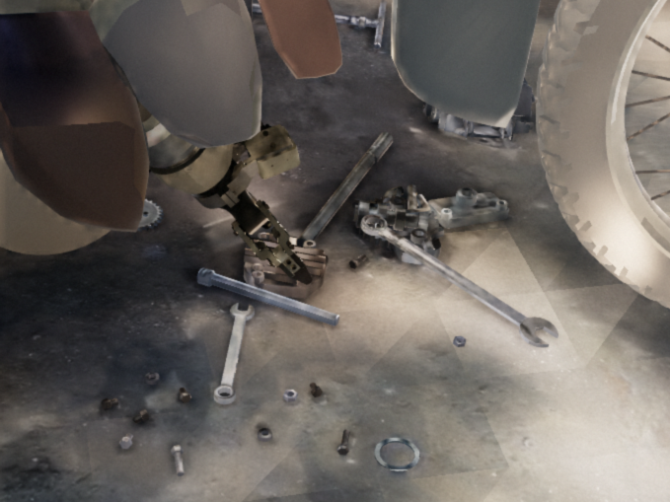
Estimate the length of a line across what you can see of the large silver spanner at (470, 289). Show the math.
True size ≈ 22.2 cm
Endpoints: (361, 222), (537, 331)
Size in the image = √((537 - 361)² + (331 - 222)²) = 207 px
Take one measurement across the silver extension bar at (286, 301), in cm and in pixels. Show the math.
True size ≈ 15.4 cm
Endpoints: (197, 274), (339, 318)
Size in the image = √((339 - 197)² + (318 - 274)²) = 149 px
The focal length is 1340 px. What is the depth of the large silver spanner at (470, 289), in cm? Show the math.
Depth = focal length · true size / size in the image = 1340 · 22.2 / 207 = 143.7 cm
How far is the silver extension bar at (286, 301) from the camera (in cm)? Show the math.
Depth = focal length · true size / size in the image = 1340 · 15.4 / 149 = 138.5 cm
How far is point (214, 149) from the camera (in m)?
1.232
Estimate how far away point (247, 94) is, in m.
0.879
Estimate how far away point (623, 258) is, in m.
1.185
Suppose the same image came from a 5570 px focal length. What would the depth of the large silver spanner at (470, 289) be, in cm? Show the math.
Depth = focal length · true size / size in the image = 5570 · 22.2 / 207 = 597.4 cm
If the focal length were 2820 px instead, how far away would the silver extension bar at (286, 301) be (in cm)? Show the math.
Depth = focal length · true size / size in the image = 2820 · 15.4 / 149 = 291.5 cm
